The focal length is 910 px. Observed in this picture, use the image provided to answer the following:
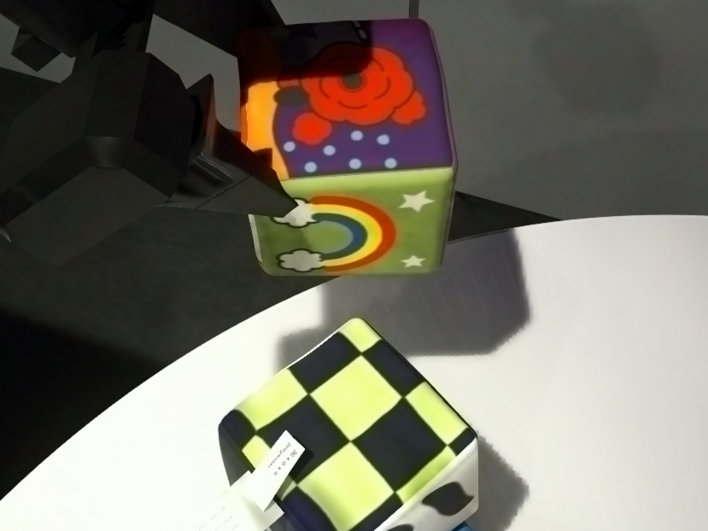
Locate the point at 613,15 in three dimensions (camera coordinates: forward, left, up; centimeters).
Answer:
(106.7, -30.7, 29.6)

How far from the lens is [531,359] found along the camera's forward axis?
20.70 inches

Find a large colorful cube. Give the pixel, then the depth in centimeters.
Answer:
(359, 160), 32.6 centimeters

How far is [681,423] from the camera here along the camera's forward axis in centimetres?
50.3

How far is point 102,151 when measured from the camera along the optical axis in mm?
239

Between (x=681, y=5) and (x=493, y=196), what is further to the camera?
(x=493, y=196)

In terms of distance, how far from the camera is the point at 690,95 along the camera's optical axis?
1.125 metres

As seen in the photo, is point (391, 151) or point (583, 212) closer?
point (391, 151)

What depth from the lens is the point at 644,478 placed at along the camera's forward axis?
1.600ft

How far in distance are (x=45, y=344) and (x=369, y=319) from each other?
0.951 metres

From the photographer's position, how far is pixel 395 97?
338 mm

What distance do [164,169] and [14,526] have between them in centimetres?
31.5

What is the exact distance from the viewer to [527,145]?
1.310m

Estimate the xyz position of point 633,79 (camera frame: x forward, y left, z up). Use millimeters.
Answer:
(1137, -352, 234)

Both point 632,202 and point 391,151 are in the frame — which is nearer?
point 391,151

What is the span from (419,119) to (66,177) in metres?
0.138

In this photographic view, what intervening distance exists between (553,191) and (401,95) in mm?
1076

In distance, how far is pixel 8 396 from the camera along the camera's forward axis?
1326 mm
